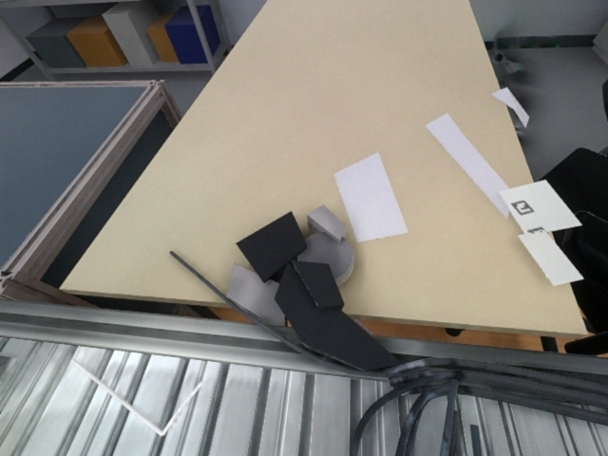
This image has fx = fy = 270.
How far would I have to move to get from the spot at (238, 377) to the spot at (482, 66) in a straight line?
A) 494 mm B) 711 mm C) 1022 mm
B) 711 mm
What distance is the spot at (50, 206) from the camera at?
A) 340 mm B) 221 mm C) 525 mm
C) 525 mm
depth of the spot at (482, 66)
A) 92 mm B) 168 mm C) 561 mm D) 307 mm
C) 561 mm
ok so the spot at (449, 330) and the spot at (446, 241), which one is further away from the camera in this shot
A) the spot at (449, 330) B) the spot at (446, 241)
A) the spot at (449, 330)
From where this photo was taken, how far away is the spot at (473, 21)?
A) 1232 mm B) 2225 mm C) 378 mm D) 682 mm
D) 682 mm
I'd like the distance from the camera to the spot at (560, 236).
A) 629 mm B) 1770 mm C) 1055 mm
A) 629 mm
